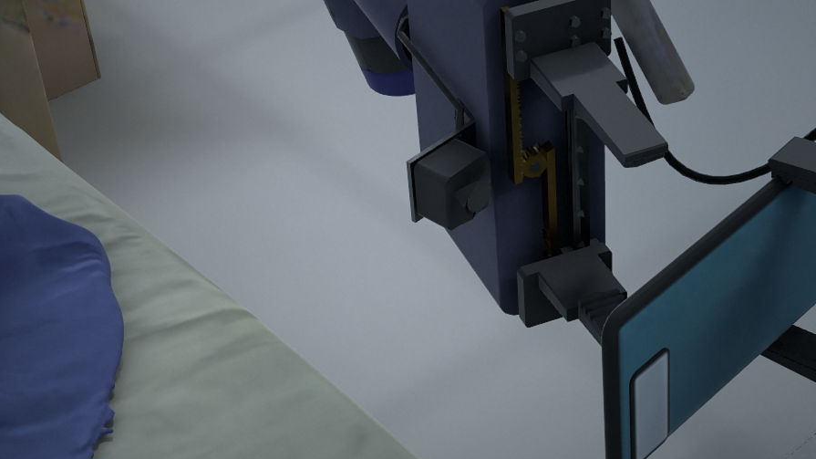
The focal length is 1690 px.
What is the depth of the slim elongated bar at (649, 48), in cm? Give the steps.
Actual size ≈ 1.9 cm
Endpoints: (634, 57), (670, 38)
Size in the image = sqrt((670 - 634)^2 + (57 - 38)^2) = 41 px
Depth = focal length * actual size / size in the image = 1690 * 1.9 / 41 = 78.3 cm
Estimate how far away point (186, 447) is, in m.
1.094
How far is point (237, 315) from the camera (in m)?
1.198
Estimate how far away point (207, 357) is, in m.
1.163
